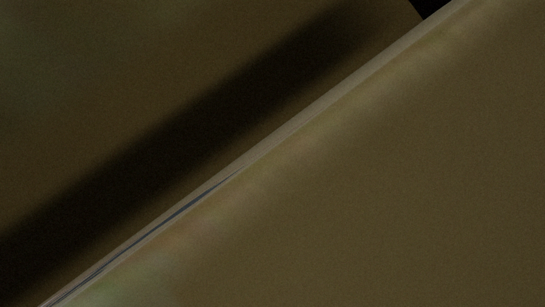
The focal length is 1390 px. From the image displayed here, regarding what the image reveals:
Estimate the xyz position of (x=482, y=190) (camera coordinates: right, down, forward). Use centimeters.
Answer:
(4.6, 0.8, 30.5)

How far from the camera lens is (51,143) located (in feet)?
1.444

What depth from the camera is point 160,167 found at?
45.9 centimetres

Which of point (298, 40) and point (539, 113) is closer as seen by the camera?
point (539, 113)

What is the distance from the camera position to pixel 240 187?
27.3cm

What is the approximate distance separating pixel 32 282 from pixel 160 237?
0.170 meters

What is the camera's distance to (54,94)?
0.446 metres

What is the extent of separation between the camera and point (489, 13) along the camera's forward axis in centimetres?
32.6

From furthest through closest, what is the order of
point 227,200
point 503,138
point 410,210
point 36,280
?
point 36,280 > point 503,138 > point 410,210 > point 227,200

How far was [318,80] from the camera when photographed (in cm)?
50.6

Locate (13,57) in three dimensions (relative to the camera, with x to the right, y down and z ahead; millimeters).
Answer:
(-82, -30, 442)

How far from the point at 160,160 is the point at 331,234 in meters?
0.187

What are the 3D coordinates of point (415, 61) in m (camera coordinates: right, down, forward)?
(0.032, -0.020, 0.308)

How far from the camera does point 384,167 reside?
0.293m

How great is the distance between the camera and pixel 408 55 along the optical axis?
1.014 feet

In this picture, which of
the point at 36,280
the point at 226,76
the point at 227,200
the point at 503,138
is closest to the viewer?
the point at 227,200

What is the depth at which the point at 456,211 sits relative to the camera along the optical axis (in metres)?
0.299

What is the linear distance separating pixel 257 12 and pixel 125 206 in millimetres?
96

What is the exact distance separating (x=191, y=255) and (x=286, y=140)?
37 mm

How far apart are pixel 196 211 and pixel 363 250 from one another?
3.7cm

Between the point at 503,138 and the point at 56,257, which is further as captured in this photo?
the point at 56,257

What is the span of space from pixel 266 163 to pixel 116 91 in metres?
0.188

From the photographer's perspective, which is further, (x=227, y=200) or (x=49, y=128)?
(x=49, y=128)
